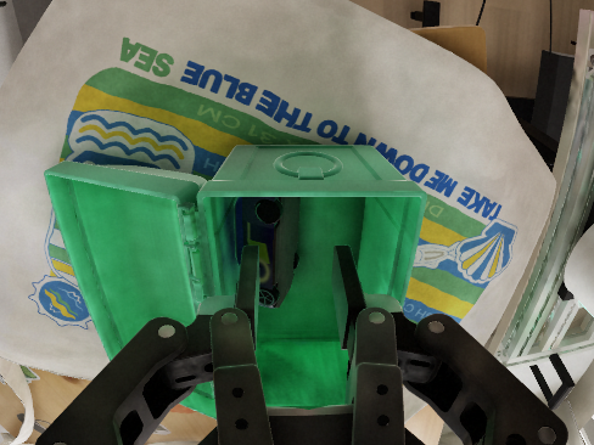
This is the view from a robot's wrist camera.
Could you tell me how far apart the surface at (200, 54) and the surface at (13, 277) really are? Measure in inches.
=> 7.2 in
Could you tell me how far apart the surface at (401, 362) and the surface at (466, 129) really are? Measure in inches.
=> 4.6 in
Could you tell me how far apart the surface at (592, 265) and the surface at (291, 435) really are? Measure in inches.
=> 19.5 in
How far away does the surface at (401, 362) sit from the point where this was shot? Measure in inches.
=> 4.6 in
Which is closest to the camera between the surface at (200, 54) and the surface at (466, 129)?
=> The surface at (200, 54)
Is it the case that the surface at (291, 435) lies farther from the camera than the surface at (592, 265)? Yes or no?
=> No
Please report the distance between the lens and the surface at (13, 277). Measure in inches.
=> 8.0 in
